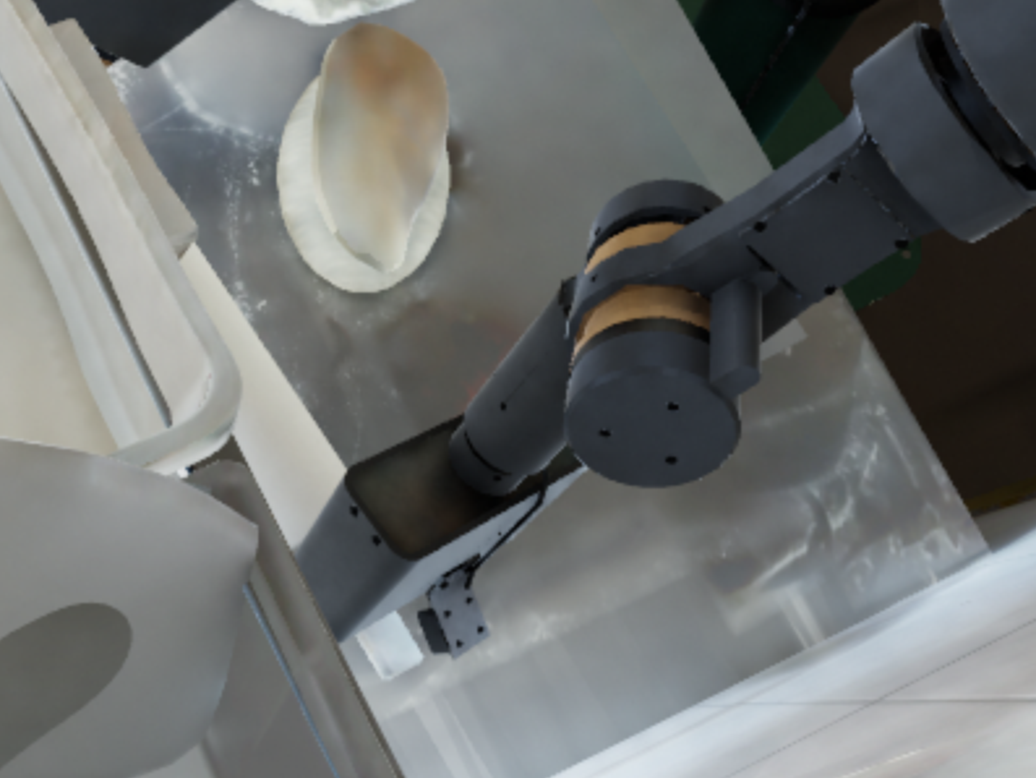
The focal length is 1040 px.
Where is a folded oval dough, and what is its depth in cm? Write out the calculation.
Pixel: (369, 116)
Edges: (357, 258), (395, 31)
Size in the image = sqrt((395 - 357)^2 + (258 - 31)^2) = 230 px
Real size: about 15.0 cm
Depth = focal length * real size / size in the image = 1040 * 15.0 / 230 = 67.8 cm
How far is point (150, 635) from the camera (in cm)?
28.8
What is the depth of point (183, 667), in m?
0.305
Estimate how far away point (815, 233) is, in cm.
28.8
